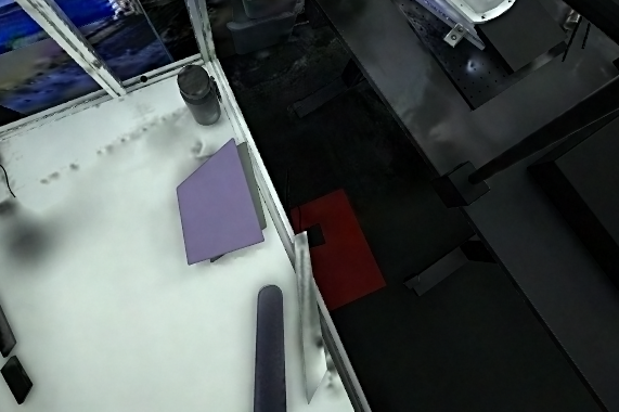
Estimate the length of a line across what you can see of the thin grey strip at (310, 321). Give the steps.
Actual span ≈ 35.3 cm
Edges: (303, 230), (316, 387)
Span in pixels = √((316 - 303)² + (387 - 230)²) = 158 px
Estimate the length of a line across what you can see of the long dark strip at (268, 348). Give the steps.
Actual span ≈ 6.4 cm
Edges: (256, 348), (284, 348)
Span in pixels = 284 - 256 = 28 px
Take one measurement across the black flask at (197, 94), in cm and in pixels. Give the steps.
Actual span ≈ 8.2 cm
Edges: (185, 101), (217, 85)
Span in pixels = √((217 - 185)² + (101 - 85)²) = 36 px
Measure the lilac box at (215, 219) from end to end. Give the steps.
Actual span ≈ 21.4 cm
Edges: (200, 166), (226, 253)
Span in pixels = √((226 - 200)² + (253 - 166)²) = 91 px
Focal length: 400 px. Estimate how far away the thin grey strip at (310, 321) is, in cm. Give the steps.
Depth = focal length · actual span / span in pixels = 400 · 35.3 / 158 = 89.4 cm
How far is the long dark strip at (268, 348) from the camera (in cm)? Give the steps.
Depth = focal length · actual span / span in pixels = 400 · 6.4 / 28 = 91.4 cm
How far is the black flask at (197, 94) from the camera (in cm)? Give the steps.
Depth = focal length · actual span / span in pixels = 400 · 8.2 / 36 = 91.1 cm
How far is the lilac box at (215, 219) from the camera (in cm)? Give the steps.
Depth = focal length · actual span / span in pixels = 400 · 21.4 / 91 = 94.1 cm
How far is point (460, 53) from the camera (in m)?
0.975
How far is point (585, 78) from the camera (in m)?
0.992
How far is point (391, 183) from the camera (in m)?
1.832
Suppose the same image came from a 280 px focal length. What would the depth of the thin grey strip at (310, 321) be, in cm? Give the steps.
Depth = focal length · actual span / span in pixels = 280 · 35.3 / 158 = 62.6 cm
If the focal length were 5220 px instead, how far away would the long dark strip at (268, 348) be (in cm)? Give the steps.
Depth = focal length · actual span / span in pixels = 5220 · 6.4 / 28 = 1193.1 cm
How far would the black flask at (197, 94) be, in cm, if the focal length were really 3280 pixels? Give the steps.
Depth = focal length · actual span / span in pixels = 3280 · 8.2 / 36 = 747.1 cm
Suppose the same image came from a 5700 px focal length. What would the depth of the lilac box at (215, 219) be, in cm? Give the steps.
Depth = focal length · actual span / span in pixels = 5700 · 21.4 / 91 = 1340.4 cm
